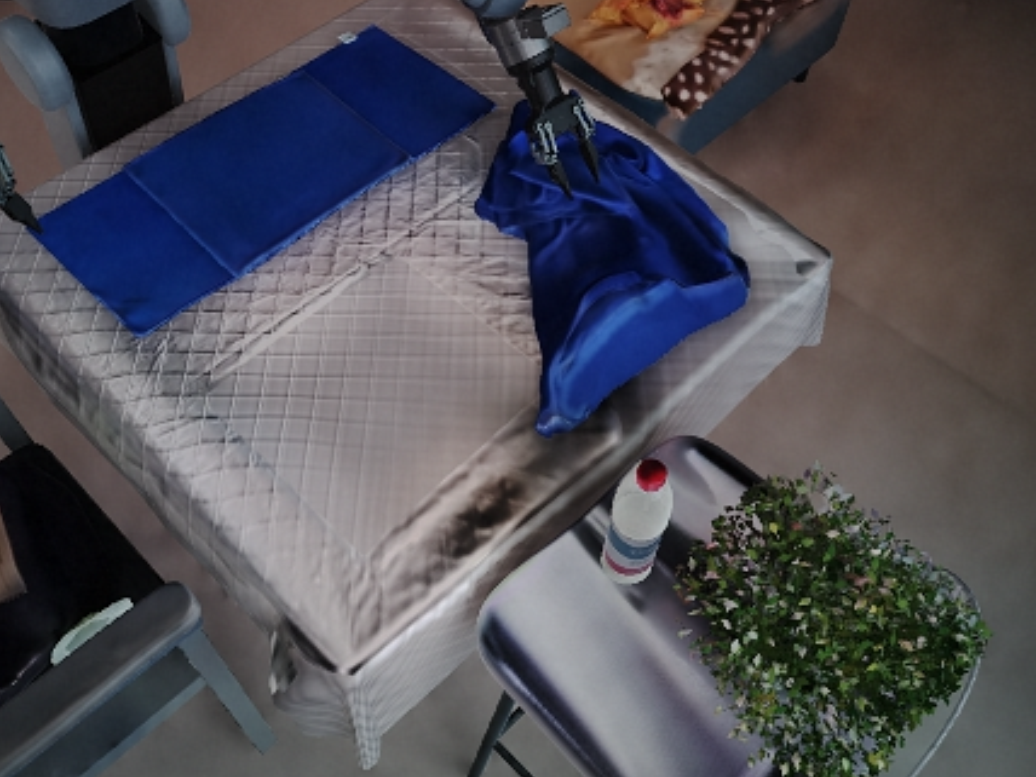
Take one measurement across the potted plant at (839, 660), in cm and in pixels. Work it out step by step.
Actual size: about 26.1 cm
Edges: (711, 539), (914, 730)
Size in pixels = sqrt((914 - 711)^2 + (730 - 539)^2) = 279 px
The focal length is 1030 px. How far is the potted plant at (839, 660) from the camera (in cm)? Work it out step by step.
Distance = focal length * actual size / size in pixels = 1030 * 26.1 / 279 = 96.4 cm
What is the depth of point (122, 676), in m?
1.24
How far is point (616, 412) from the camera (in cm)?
137.3
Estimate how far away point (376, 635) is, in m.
1.20
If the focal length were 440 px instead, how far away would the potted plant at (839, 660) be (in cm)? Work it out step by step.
Distance = focal length * actual size / size in pixels = 440 * 26.1 / 279 = 41.2 cm
